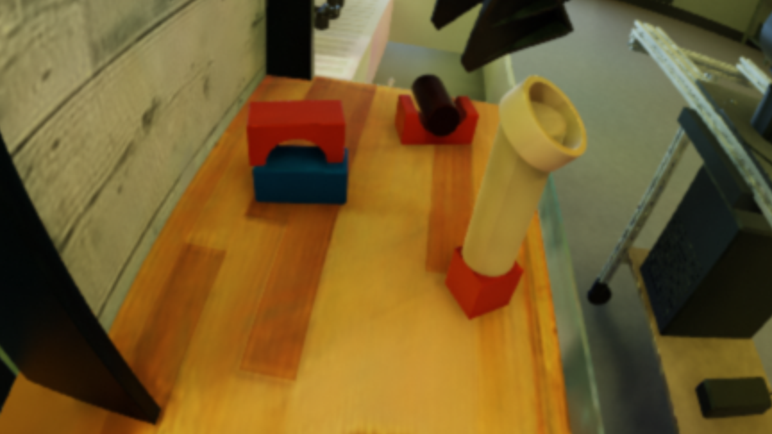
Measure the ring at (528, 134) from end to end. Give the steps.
Actual span ≈ 3.8 cm
Edge pixels: (516, 85), (568, 163)
Span in pixels = √((568 - 516)² + (163 - 85)²) = 94 px
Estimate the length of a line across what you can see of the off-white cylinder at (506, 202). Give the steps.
Actual span ≈ 2.7 cm
Edge pixels: (478, 194), (533, 210)
Span in pixels = √((533 - 478)² + (210 - 194)²) = 57 px
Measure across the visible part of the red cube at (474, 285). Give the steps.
Actual span ≈ 3.8 cm
Edge pixels: (447, 278), (512, 295)
Span in pixels = √((512 - 447)² + (295 - 278)²) = 67 px
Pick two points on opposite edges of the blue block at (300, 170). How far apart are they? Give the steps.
Actual span ≈ 3.7 cm
Edge pixels: (299, 203), (301, 146)
Span in pixels = √((301 - 299)² + (203 - 146)²) = 57 px
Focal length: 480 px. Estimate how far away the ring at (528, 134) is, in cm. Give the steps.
Depth = focal length × actual span / span in pixels = 480 × 3.8 / 94 = 19.4 cm
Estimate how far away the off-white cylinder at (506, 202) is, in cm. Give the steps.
Depth = focal length × actual span / span in pixels = 480 × 2.7 / 57 = 22.7 cm
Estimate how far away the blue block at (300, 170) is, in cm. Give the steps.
Depth = focal length × actual span / span in pixels = 480 × 3.7 / 57 = 31.2 cm
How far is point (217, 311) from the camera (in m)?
0.231
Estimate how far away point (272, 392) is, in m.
0.206
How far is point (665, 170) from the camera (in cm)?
76.7
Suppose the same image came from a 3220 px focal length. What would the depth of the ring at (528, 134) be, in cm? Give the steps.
Depth = focal length × actual span / span in pixels = 3220 × 3.8 / 94 = 130.2 cm
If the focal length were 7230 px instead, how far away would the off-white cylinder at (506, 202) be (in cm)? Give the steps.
Depth = focal length × actual span / span in pixels = 7230 × 2.7 / 57 = 342.5 cm
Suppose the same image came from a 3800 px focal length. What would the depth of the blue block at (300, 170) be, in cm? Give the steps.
Depth = focal length × actual span / span in pixels = 3800 × 3.7 / 57 = 246.7 cm
